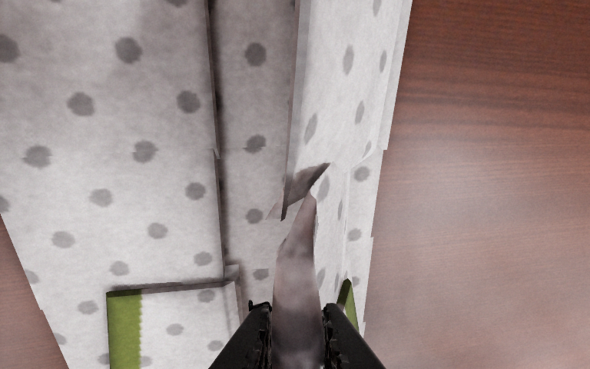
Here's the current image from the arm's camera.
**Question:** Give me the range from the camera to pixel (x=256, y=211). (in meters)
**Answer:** Estimated at 0.15 m.

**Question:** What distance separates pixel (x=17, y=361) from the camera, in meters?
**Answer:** Around 0.16 m.

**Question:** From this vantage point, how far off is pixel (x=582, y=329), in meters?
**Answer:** 0.30 m from the camera.

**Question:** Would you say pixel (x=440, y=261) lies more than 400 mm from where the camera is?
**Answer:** No.

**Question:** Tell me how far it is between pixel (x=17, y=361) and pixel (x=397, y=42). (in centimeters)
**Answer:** Looks like 24 cm.

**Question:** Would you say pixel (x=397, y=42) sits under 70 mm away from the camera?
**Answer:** No.

